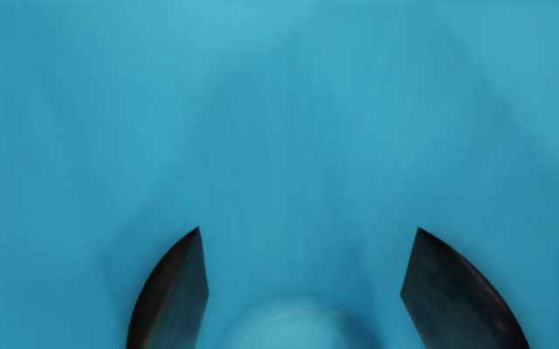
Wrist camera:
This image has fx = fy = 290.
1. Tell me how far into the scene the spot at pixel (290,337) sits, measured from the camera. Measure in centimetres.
9.0 centimetres
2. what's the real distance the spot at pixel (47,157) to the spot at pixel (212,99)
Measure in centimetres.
3.1 centimetres
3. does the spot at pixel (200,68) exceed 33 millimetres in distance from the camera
Yes
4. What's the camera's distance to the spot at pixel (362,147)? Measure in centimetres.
6.6 centimetres
